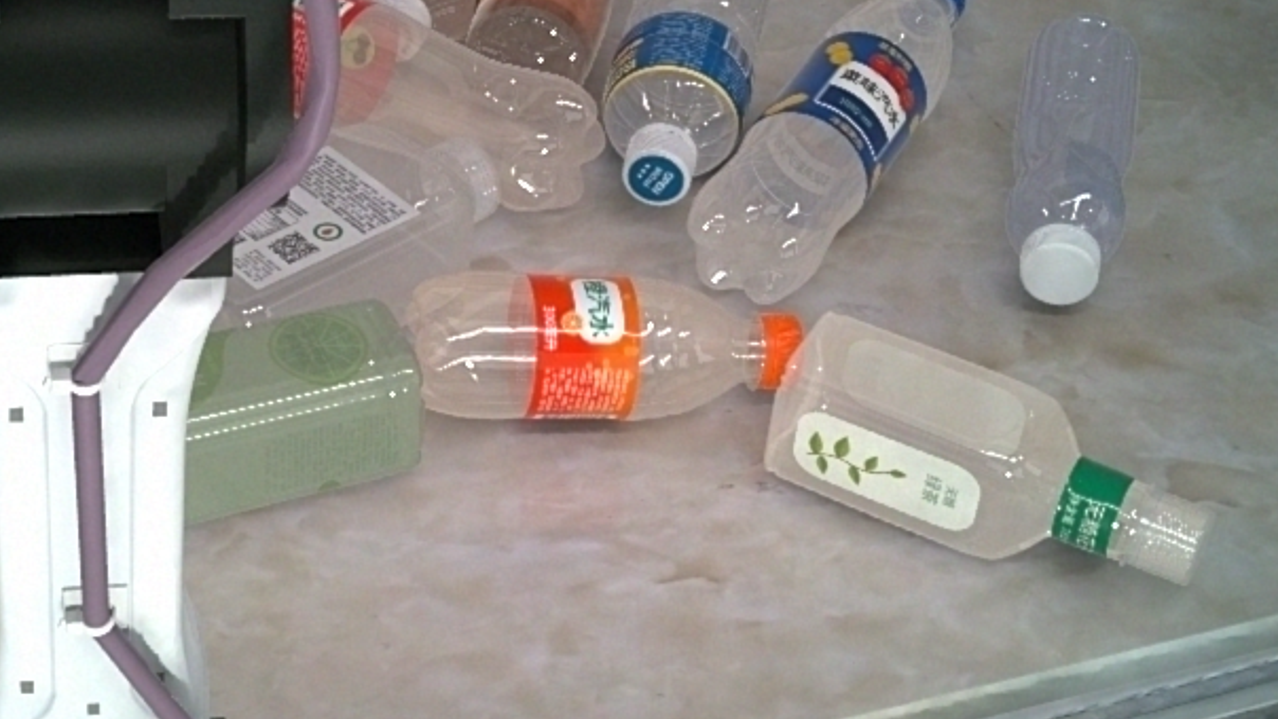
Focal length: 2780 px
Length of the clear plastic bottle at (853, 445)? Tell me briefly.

Maybe 0.145 m.

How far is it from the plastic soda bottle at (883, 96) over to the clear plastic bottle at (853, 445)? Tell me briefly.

Straight line: 0.216 m.

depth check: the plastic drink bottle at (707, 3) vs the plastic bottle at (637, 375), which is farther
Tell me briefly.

The plastic drink bottle, by depth.

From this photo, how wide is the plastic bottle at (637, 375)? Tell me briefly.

Around 0.056 m, I'd say.

